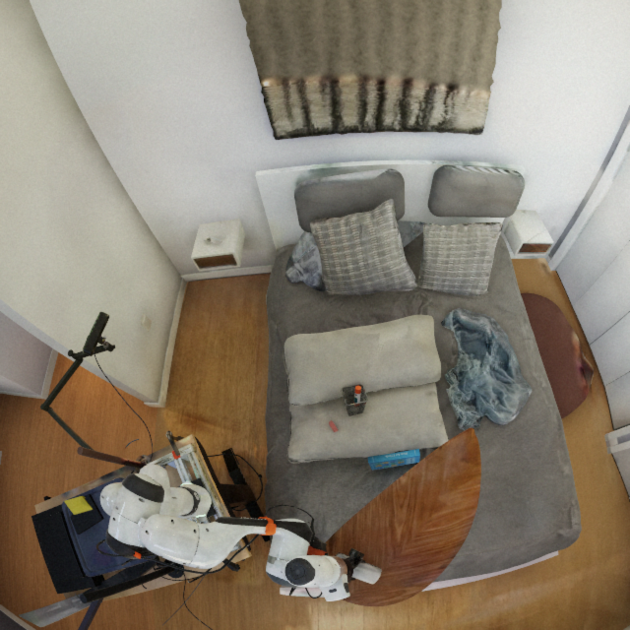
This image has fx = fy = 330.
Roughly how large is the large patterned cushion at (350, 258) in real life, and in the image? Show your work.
True size ≈ 45.6 cm
Opposite edges: (322, 266), (402, 244)
Size in pixels = √((402 − 322)² + (266 − 244)²) = 83 px
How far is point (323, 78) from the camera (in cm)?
128.2
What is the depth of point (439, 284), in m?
1.818
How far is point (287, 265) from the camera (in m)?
2.008
